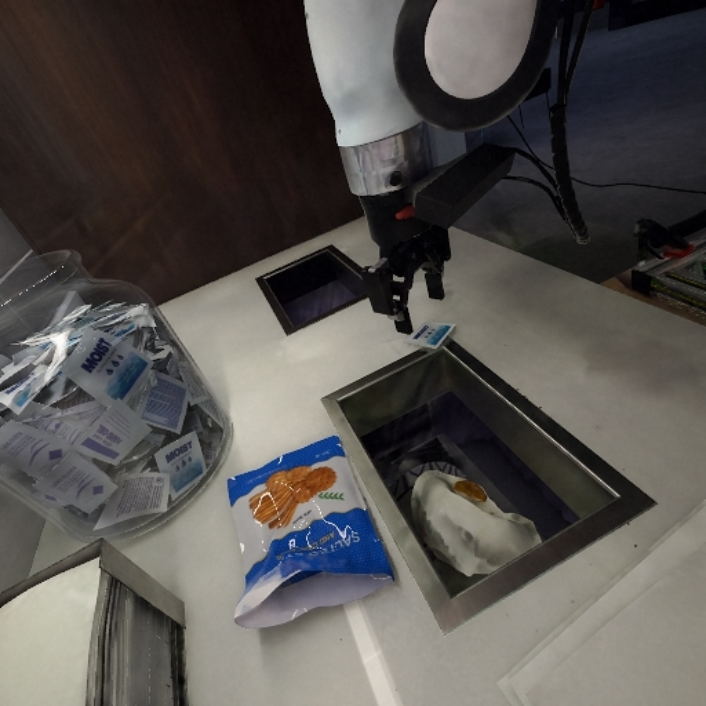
[request] Quick one: the white paper sheet near column 543, row 659 or the blue snack bag near column 326, row 516, which is farther out from the camera? Answer in a sentence.
[reply] Of the blue snack bag near column 326, row 516 and the white paper sheet near column 543, row 659, the one with the larger depth is the blue snack bag.
[request] In terms of distance to the camera, which is greater: the metal napkin holder near column 179, row 681 or the spot at column 628, row 337? Answer in a sentence.
[reply] Of the two, the metal napkin holder near column 179, row 681 and the spot at column 628, row 337, the farther is the spot at column 628, row 337.
[request] How far away does the spot at column 594, row 435 sit from the point where this was shot? [centimetres] Answer in a sentence.
[reply] The distance from the camera to the spot at column 594, row 435 is 37 cm.
[request] How far apart are the white paper sheet near column 543, row 659 and the blue snack bag near column 326, row 516 in real space, point to point? [centimetres] Reply in plain English.
[reply] Straight-line distance, the white paper sheet near column 543, row 659 to the blue snack bag near column 326, row 516: 18 cm.
[request] Say the depth of the spot at column 50, row 36. [centimetres] Answer in a sentence.
[reply] The estimated depth of the spot at column 50, row 36 from the camera is 66 cm.
[request] Work out how far the spot at column 50, row 36 is from the metal napkin holder near column 179, row 681. [centimetres] Answer in a sentence.
[reply] distance from the spot at column 50, row 36 to the metal napkin holder near column 179, row 681 is roughly 92 cm
[request] Is the spot at column 190, row 530 less than 60 cm from the camera? (Y/N)
[reply] Y
[request] what's the real distance the spot at column 594, row 435 to the spot at column 248, row 663
[centimetres] Answer in a sentence.
[reply] Going straight from the spot at column 594, row 435 to the spot at column 248, row 663 covers 34 cm.
